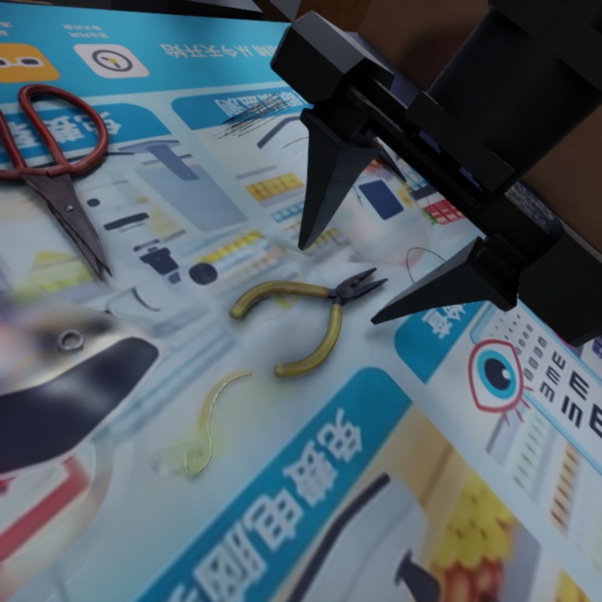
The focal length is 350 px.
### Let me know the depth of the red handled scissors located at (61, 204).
Its depth is about 7.8 inches.

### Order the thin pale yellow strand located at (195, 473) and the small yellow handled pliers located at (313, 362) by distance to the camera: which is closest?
The closer one is the thin pale yellow strand.

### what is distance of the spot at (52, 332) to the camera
6.6 inches.

